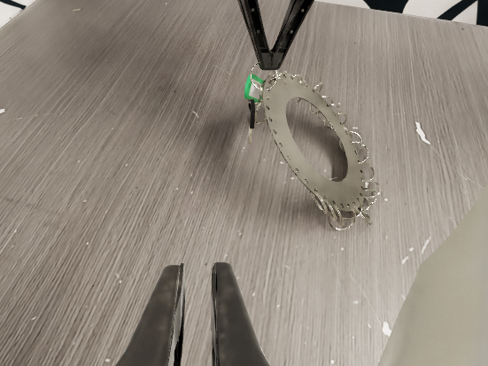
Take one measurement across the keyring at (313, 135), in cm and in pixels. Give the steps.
Physical span: about 14.8 cm
Edges: (269, 73), (366, 210)
Span in pixels = sqrt((366 - 269)^2 + (210 - 73)^2) = 168 px
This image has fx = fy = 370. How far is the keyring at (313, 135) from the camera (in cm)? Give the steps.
Depth = focal length * physical span / span in pixels = 370 * 14.8 / 168 = 32.6 cm
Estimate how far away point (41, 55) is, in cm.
47.4
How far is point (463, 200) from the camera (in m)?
0.347
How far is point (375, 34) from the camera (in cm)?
53.8
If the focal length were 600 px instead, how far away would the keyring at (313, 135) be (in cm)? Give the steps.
Depth = focal length * physical span / span in pixels = 600 * 14.8 / 168 = 52.9 cm
